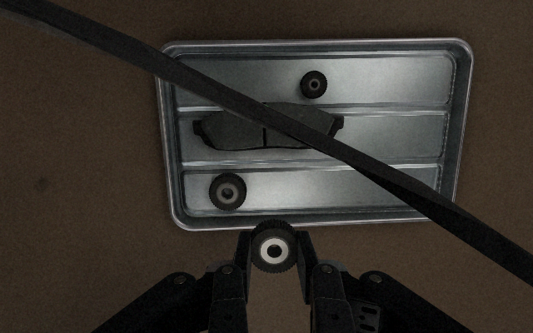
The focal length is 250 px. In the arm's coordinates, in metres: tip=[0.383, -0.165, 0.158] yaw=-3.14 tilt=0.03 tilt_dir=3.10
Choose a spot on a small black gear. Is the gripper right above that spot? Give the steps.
Small black gear: at (309, 88)
Spot straight below the gripper: (269, 205)
Gap right in the picture: about 0.030 m
Gap up in the picture: about 0.096 m
Picture right, in the arm's axes = (cos(yaw), sin(yaw)) = (cos(-3.14), sin(-3.14)) = (-1.000, -0.002)
Picture up, in the arm's axes = (-sin(yaw), cos(yaw)) = (0.002, -1.000)
Move = gap right * picture right + gap up * picture up = 0.030 * (-1.000, -0.002) + 0.096 * (0.002, -1.000) = (-0.030, -0.096) m
Goal = tip + move = (0.383, -0.165) + (-0.030, -0.096) = (0.353, -0.261) m
Distance to move = sqrt((-0.030)^2 + (-0.096)^2) = 0.101 m
Lined up (within 0.02 m)? 0.101 >= 0.02, so no
